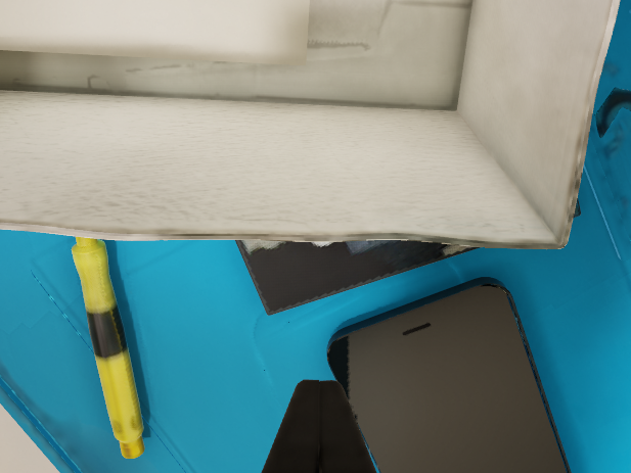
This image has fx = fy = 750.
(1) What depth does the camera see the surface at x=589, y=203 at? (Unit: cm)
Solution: I'd say 24.6 cm.
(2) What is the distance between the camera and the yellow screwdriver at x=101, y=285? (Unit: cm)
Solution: The camera is 23.8 cm from the yellow screwdriver at x=101, y=285.
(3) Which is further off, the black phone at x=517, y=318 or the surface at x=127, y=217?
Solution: Farther: the black phone at x=517, y=318
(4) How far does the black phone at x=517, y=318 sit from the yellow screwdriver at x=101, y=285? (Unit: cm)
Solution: About 13.8 cm, straight-line.
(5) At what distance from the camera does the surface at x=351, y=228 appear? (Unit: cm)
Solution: It's 14.4 cm away.
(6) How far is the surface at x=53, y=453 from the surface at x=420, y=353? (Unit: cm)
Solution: Just about 13.8 cm.
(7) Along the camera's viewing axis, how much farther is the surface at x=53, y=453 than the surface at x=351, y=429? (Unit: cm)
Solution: 17.2 cm more distance.
